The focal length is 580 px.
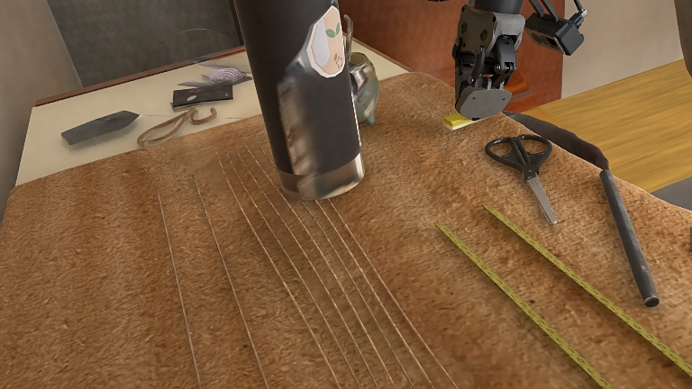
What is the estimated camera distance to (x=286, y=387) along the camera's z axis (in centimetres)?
40.1

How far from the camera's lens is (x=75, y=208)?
0.678 meters

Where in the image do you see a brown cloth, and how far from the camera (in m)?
[77, 266], 0.574 m

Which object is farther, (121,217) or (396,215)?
(121,217)

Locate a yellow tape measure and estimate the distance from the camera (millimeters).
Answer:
(667, 349), 373 millimeters

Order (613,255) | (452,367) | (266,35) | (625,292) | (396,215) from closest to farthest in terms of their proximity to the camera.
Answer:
(452,367), (625,292), (613,255), (266,35), (396,215)

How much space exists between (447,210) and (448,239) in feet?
0.156

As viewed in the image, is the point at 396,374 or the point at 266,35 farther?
the point at 266,35

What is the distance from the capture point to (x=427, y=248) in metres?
0.511

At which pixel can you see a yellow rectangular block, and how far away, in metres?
(459, 122), 0.658 metres

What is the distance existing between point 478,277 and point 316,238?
161 mm

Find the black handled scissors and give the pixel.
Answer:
[529, 166]

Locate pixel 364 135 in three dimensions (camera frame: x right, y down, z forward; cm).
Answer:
(2.3, -7.4, 72.3)

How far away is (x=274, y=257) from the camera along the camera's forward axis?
536mm

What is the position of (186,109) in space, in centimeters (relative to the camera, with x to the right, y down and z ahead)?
(-25.1, -13.4, 91.4)

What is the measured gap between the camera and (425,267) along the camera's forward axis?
48.9 cm

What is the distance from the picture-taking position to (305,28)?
515 millimetres

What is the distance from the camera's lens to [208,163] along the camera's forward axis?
722 millimetres

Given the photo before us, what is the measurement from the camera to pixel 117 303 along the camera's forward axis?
1.689 ft

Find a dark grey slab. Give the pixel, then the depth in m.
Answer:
(103,130), 0.864 m

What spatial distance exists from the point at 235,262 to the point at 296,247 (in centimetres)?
5.8

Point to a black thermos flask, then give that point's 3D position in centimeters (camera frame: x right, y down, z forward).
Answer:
(306, 161), at (-3.9, -3.3, 58.1)

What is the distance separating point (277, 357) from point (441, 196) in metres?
0.241
